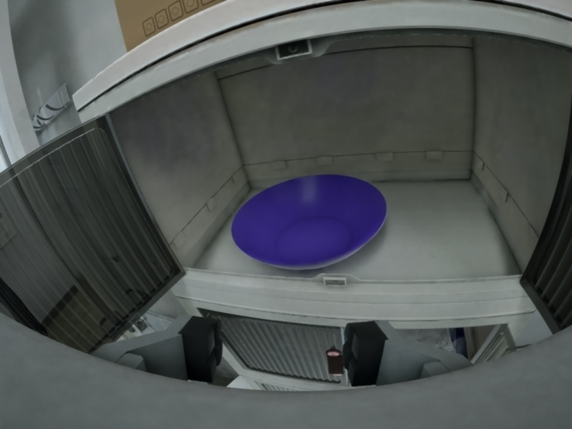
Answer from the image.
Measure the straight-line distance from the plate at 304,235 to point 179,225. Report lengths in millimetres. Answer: approx. 178 mm
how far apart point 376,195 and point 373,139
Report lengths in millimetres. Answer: approx. 136 mm
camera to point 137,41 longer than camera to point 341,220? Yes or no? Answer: no
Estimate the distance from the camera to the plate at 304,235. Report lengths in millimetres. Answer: approx. 368 mm
